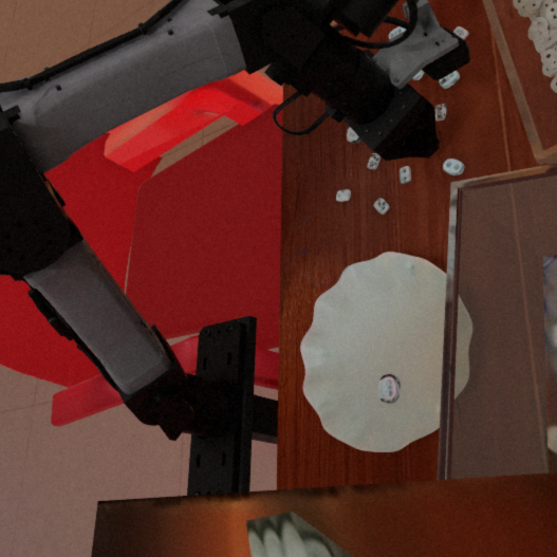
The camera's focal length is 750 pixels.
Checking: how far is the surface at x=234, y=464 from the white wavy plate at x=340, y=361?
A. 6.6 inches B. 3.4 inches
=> A
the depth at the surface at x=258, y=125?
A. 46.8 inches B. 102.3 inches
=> A
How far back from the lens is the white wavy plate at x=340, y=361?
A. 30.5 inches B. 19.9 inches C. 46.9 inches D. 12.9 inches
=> A
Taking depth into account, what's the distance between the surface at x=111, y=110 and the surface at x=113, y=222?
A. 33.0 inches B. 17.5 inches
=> A
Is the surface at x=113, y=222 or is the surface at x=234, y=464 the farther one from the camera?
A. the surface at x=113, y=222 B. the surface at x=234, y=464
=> A
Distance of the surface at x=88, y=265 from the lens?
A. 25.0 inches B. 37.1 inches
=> A
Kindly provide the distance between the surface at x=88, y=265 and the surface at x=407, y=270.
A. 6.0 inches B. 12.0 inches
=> B
